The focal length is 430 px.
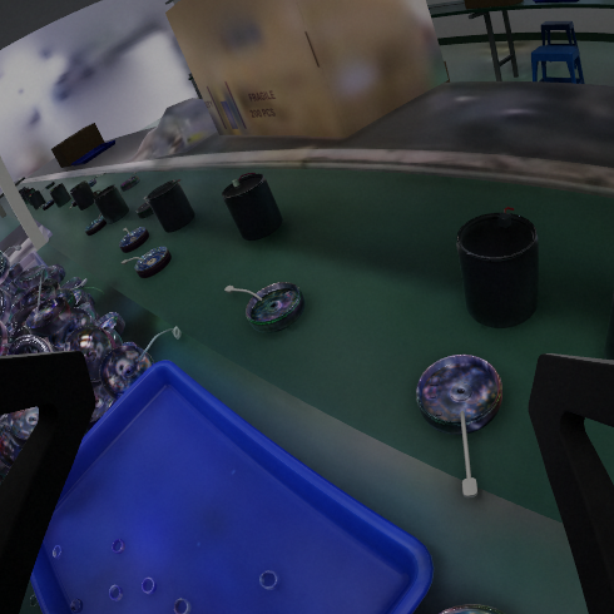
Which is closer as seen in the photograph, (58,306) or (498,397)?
(498,397)

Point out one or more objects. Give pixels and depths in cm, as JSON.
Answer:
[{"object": "blue plastic tray", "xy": [246, 519], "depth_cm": 28.6}, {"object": "black cylindrical container", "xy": [506, 283], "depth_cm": 30.0}]

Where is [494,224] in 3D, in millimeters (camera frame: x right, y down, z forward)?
(154, -68, 326)

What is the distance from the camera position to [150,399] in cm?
41.9

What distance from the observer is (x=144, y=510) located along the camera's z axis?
1.060 feet

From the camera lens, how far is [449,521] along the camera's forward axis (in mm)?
235

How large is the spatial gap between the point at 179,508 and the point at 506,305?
311mm

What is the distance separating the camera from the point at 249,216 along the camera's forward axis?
0.58 metres

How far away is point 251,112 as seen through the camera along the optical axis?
3.330 ft

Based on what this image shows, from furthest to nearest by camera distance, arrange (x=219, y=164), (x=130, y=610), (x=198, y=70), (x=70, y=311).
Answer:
(x=198, y=70), (x=219, y=164), (x=70, y=311), (x=130, y=610)

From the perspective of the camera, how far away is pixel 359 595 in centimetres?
21.8

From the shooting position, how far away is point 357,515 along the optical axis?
23.7 centimetres

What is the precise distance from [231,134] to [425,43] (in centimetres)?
61.0

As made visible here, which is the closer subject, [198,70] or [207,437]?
[207,437]

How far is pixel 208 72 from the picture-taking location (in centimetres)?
103.8

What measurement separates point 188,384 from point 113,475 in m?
0.12

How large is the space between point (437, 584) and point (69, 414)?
23.0cm

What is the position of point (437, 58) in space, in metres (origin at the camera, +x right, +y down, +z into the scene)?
(0.312, -0.616, 0.897)
